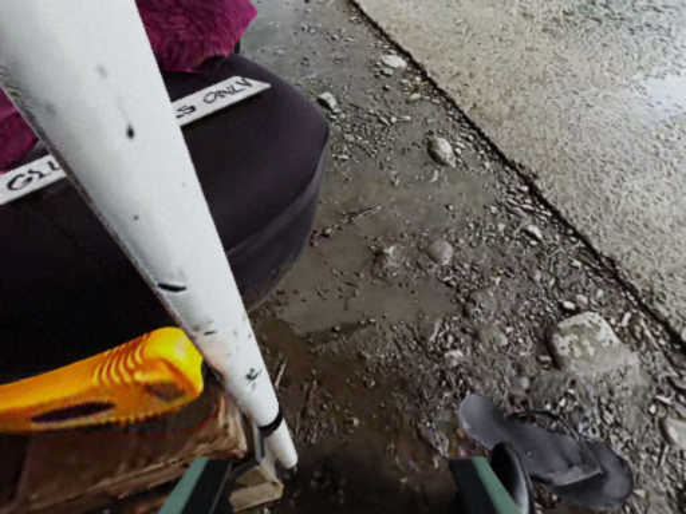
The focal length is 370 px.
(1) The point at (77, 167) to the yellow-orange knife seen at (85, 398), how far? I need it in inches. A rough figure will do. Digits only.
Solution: 5
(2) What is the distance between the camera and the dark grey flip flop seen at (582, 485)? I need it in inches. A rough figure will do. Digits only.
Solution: 20
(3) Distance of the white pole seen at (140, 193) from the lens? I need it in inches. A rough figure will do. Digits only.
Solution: 3
